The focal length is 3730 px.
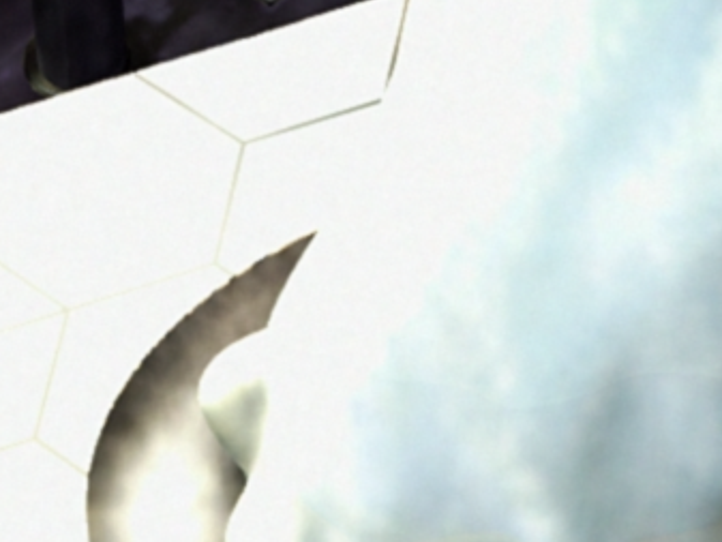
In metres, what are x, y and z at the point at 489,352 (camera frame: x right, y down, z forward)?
(0.010, 0.006, 0.297)

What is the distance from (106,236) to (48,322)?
1.1 cm

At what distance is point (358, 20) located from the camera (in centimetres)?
36.5

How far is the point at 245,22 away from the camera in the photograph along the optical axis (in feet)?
1.61

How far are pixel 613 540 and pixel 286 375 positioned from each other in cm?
3.2

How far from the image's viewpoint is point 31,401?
1.114ft

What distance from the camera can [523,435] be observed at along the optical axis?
302 mm

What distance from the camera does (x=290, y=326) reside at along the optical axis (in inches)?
12.62

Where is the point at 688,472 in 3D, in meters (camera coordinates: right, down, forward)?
(0.027, 0.016, 0.306)

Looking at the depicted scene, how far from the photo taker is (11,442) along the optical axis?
1.106 ft

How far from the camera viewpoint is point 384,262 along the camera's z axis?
30.1cm

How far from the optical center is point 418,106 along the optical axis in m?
0.30

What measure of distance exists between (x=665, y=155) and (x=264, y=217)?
0.08m

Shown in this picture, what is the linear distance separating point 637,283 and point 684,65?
0.79 inches

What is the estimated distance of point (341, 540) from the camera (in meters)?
0.32

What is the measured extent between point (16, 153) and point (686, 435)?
8.4 centimetres

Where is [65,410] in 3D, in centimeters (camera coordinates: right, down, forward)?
(-2.7, 1.3, 33.9)
